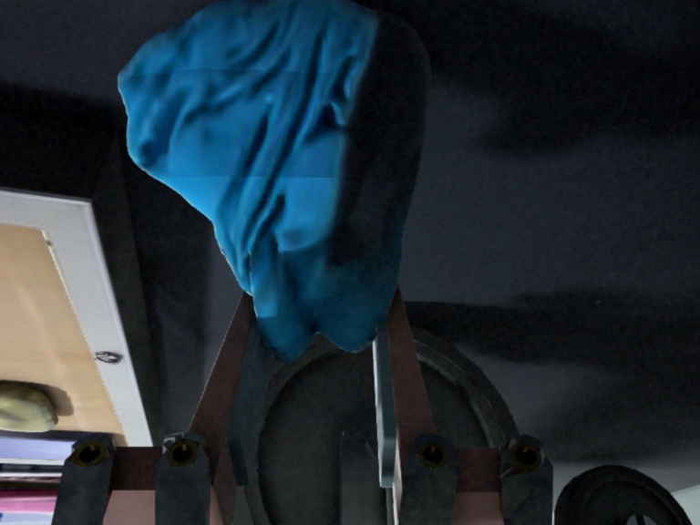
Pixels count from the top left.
the paint brush seen at (32,407) forward separation from fingertips along the gripper's axis ... 9.1cm.
left or right from the fingertips to the paint brush seen at (32,407) ... Left.
